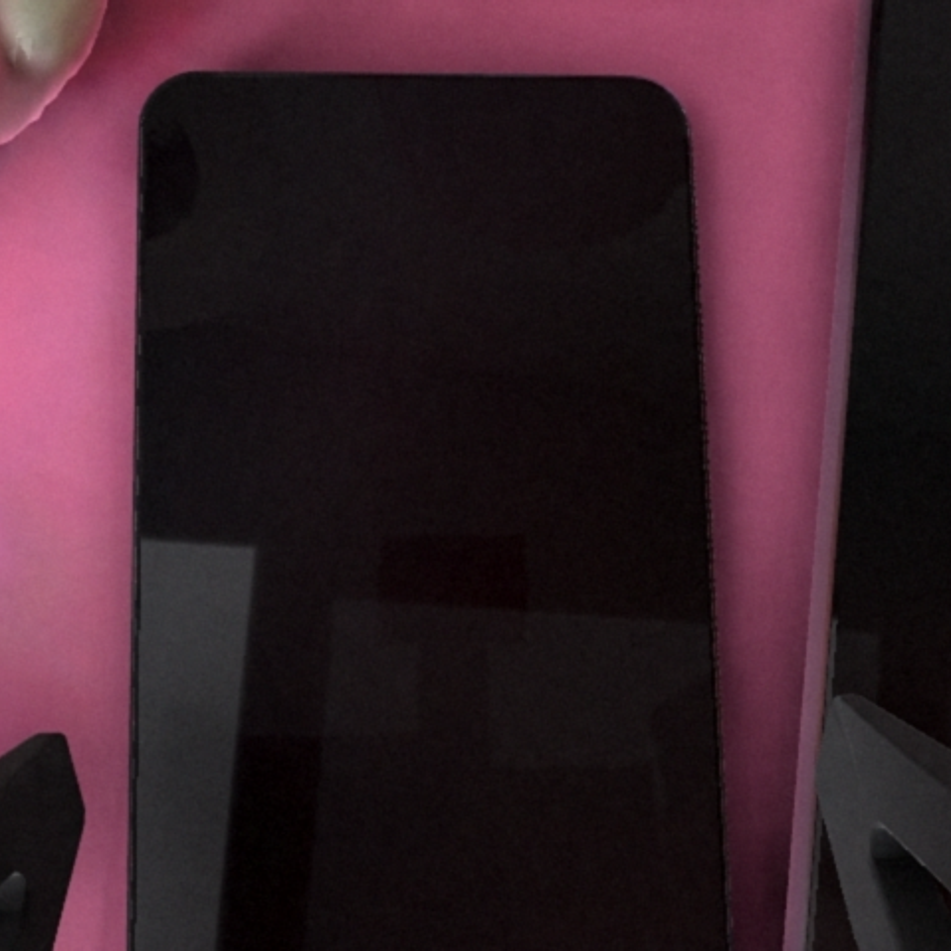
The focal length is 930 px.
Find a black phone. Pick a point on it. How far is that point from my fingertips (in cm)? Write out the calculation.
Where the fingertips would meet: pixel (458, 752), depth: about 11.1 cm
Black phone: pixel (490, 387), depth: about 13.2 cm
Forward = object depth - fingertip depth = 13.2 - 11.1 = 2.1 cm
Right of the fingertips: about 0.3 cm
Down from the fingertips: about -4.6 cm
Distance = sqrt(forward^2 + right^2 + down^2) = sqrt(2.1^2 + 0.3^2 + (-4.6)^2) = 5.1 cm
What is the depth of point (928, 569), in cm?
13.3
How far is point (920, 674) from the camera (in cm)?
13.2
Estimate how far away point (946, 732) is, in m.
0.13
